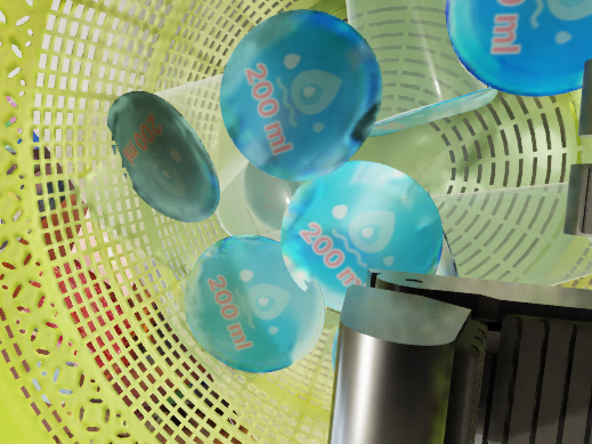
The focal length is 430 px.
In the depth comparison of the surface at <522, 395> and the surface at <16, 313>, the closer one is the surface at <522, 395>.
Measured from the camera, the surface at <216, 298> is 22 centimetres away.
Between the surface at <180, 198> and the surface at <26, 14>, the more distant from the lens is the surface at <180, 198>.
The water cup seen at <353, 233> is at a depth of 19 centimetres.
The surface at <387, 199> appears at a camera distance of 19 centimetres.
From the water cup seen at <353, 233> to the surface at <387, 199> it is 2 centimetres.
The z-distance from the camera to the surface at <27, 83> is 18 centimetres.
